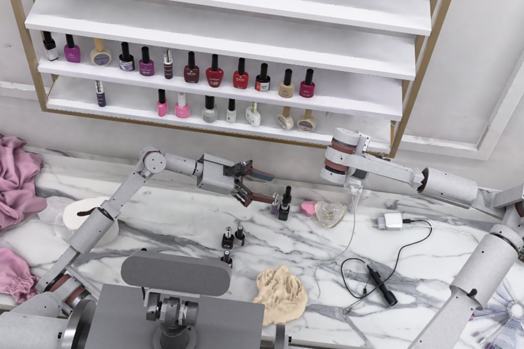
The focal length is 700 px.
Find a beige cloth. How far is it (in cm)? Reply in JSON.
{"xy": [287, 289], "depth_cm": 181.0}
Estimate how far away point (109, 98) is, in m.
1.667
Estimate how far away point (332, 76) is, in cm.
161.5
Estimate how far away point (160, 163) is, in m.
1.564
